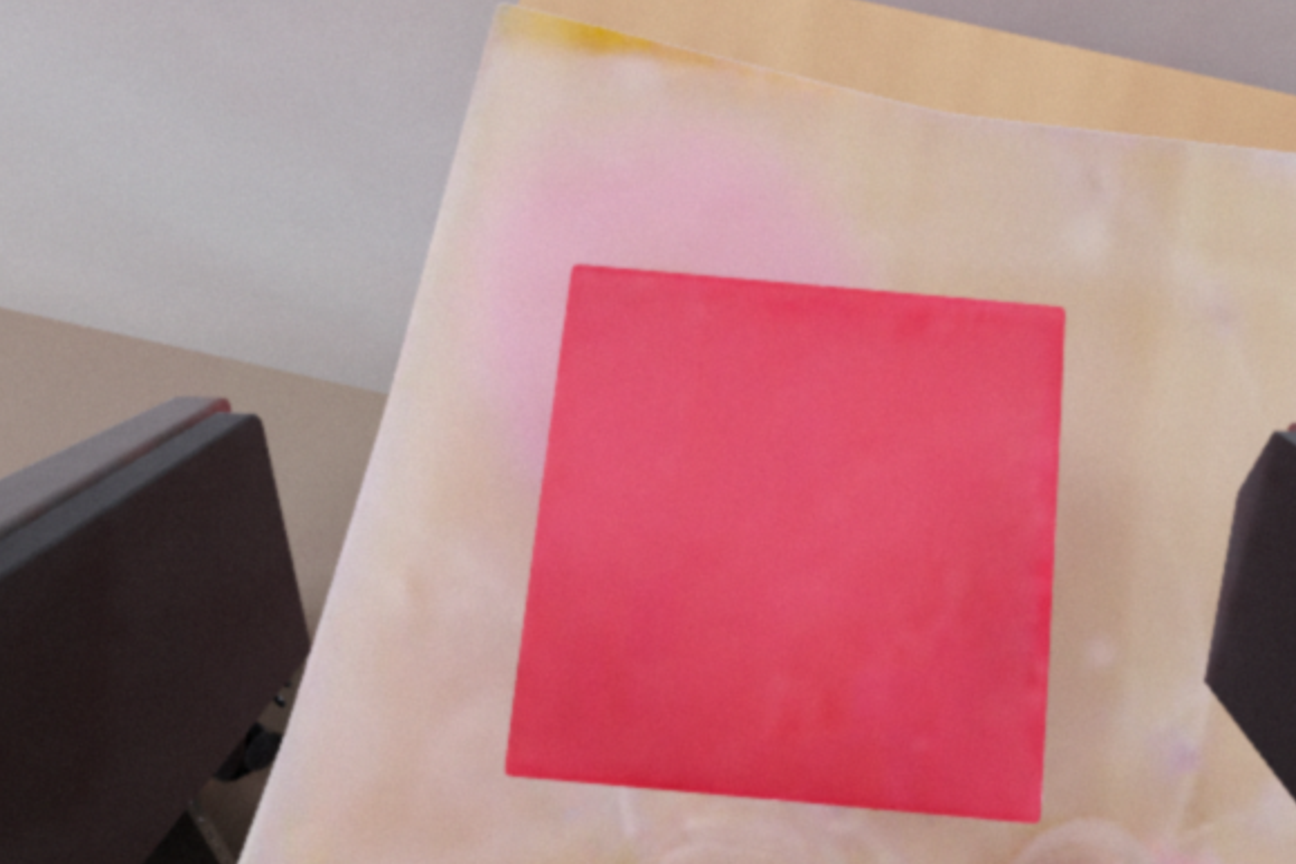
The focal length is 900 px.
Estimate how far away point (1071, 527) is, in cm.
20.7
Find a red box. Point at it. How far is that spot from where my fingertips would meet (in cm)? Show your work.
Where the fingertips would meet: at (761, 547), depth: about 7.6 cm
Red box: at (703, 549), depth: about 11.3 cm
Ahead = object depth - fingertip depth = 11.3 - 7.6 = 3.7 cm
Right of the fingertips: about -0.7 cm
Down from the fingertips: about 0.2 cm
Distance = sqrt(ahead^2 + right^2 + down^2) = sqrt(3.7^2 + (-0.7)^2 + 0.2^2) = 3.8 cm
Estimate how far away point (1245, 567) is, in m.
0.07
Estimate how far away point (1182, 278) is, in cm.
21.6
